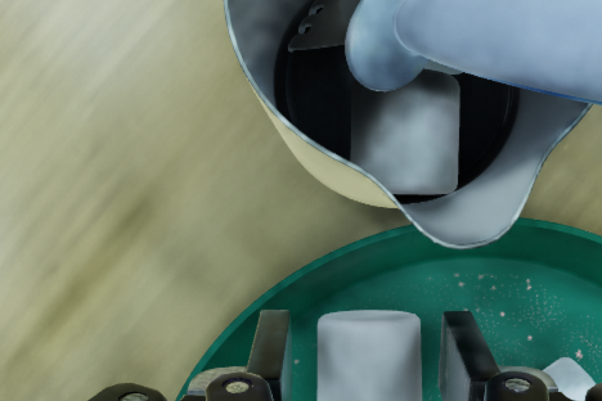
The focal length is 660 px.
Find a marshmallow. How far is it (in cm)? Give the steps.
Position in the image: (355, 391)
Opposite edges: (318, 379), (421, 379)
Size in the image = 421 - 318 = 103 px
Real size ≈ 2.6 cm
Depth = focal length * real size / size in the image = 660 * 2.6 / 103 = 16.7 cm
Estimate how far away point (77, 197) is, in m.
0.19
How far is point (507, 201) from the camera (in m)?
0.11
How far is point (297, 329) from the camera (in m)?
0.18
